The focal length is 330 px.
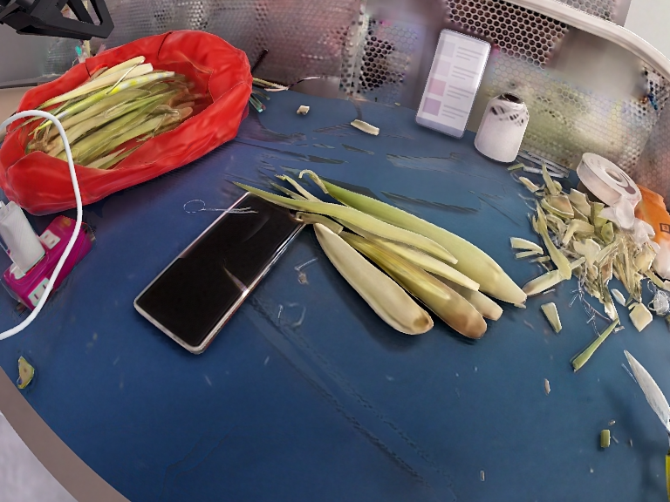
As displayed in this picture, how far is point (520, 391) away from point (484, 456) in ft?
0.202

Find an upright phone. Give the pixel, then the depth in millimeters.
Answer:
(461, 65), 417 millimeters

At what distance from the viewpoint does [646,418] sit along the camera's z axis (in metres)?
0.186

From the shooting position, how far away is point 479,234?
33.0 centimetres

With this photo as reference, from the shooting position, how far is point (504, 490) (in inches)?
6.49

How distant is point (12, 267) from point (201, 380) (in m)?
0.234

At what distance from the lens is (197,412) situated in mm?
194

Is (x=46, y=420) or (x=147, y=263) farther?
(x=147, y=263)

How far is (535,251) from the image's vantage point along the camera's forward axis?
1.042ft

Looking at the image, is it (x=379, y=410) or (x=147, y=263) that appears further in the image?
(x=147, y=263)

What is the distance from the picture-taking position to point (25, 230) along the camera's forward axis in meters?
0.206

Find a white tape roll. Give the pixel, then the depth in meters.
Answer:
(605, 175), 0.357 meters

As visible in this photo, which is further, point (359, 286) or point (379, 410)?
point (359, 286)

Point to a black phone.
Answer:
(235, 266)

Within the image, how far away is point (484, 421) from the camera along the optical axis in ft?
0.659

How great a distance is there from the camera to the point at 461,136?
461mm

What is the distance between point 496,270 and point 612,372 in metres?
0.163

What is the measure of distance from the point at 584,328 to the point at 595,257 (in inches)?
4.10

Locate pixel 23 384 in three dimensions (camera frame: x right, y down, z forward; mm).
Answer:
(-258, 111, 172)

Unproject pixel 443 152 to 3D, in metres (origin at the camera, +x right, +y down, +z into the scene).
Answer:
(0.154, -0.139, 0.439)
